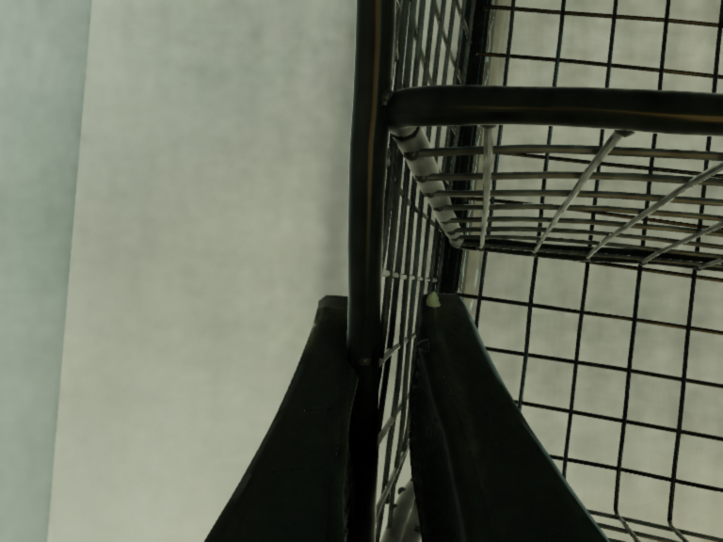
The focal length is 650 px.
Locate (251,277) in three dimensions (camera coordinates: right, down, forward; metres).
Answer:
(-0.038, 0.002, 0.228)

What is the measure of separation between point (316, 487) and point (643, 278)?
0.558 feet

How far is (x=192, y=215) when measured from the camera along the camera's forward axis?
233 millimetres

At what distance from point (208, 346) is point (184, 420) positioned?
2.7 cm

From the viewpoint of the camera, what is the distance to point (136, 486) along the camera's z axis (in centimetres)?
23.1

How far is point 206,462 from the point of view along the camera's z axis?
0.227 metres

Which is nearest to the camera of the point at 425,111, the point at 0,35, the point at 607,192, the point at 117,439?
the point at 425,111

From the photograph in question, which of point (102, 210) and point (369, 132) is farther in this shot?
point (102, 210)

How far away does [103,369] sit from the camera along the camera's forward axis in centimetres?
23.6

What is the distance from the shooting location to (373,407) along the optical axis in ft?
0.261

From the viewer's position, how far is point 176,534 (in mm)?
227

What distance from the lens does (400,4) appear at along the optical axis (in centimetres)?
6.4

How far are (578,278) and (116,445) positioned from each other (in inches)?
6.68

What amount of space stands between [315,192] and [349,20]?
0.061 m

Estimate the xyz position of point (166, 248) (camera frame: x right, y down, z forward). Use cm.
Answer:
(-7.0, -0.8, 23.4)

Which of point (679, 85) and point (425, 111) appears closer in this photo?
point (425, 111)

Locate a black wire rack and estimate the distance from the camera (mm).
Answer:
(674, 115), 57 mm

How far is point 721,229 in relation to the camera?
161mm
